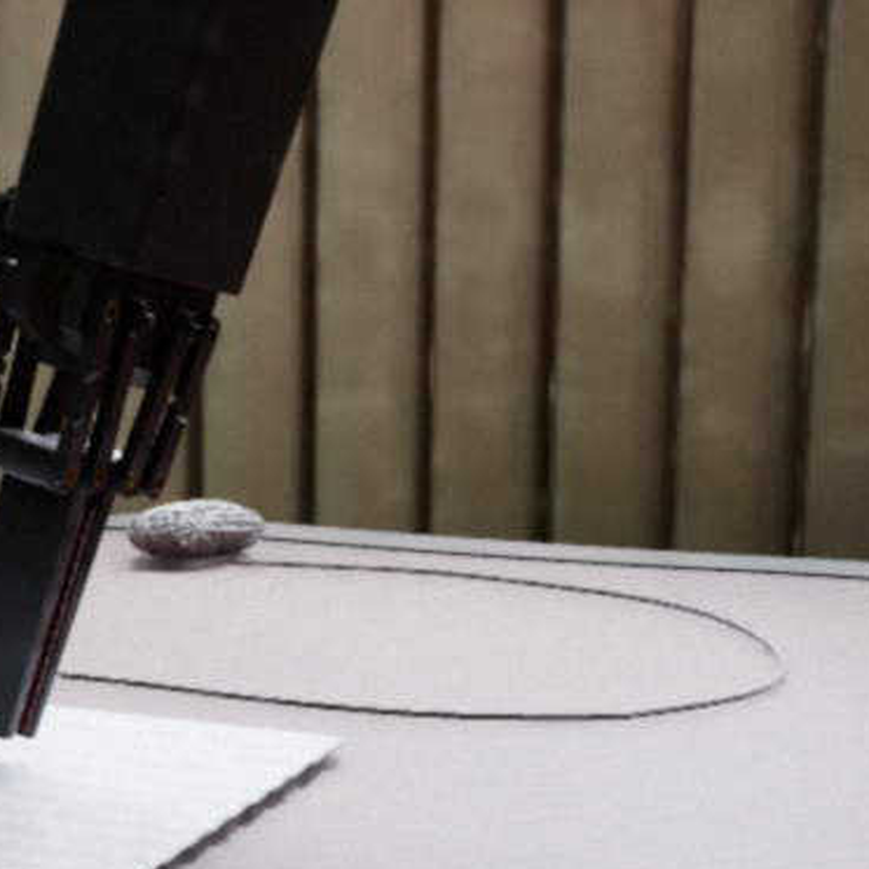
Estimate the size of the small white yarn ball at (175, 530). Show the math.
Real size ≈ 5.4 cm
Edge pixels: (128, 530), (264, 530)
Size in pixels = 264 - 128 = 136 px
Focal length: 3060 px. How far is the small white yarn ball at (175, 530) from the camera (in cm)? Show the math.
Distance from the camera = focal length · real size / size in pixels = 3060 · 5.4 / 136 = 121.5 cm
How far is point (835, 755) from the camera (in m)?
0.924
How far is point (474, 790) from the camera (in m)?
0.886
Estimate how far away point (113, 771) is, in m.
0.883
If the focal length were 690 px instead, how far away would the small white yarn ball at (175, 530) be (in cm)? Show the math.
Distance from the camera = focal length · real size / size in pixels = 690 · 5.4 / 136 = 27.4 cm
